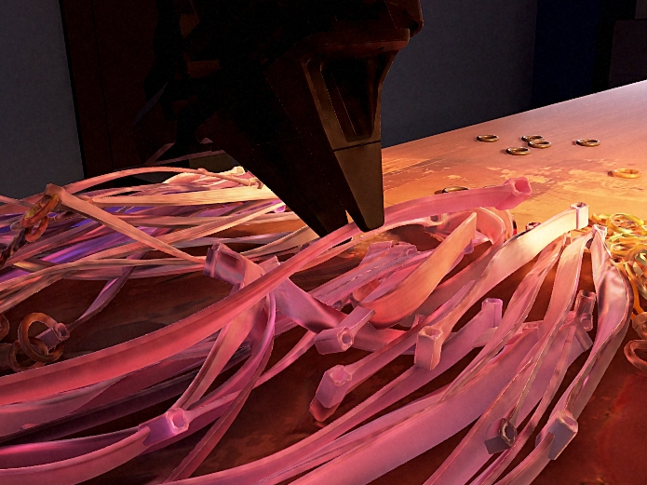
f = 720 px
- Distance, the yellow ring at (613,226) to the pink strap at (136,356)? Give it in centimeters. Number only.
= 45.0
- What is the Euclidean distance between the point at (234,269) and the point at (131,132)? Give it in centimeters. Number only.
= 11.9
- Which is closer to the camera if you compare the pink strap at (136,356) and the yellow ring at (613,226)?
= pink strap
- Need the closer of the point at (400,409) and the point at (25,291) to the camera.
= point at (400,409)
- Tell me the distance between the point at (400,409) and the point at (402,455). Give it in centimeters. Number only.
= 3.6
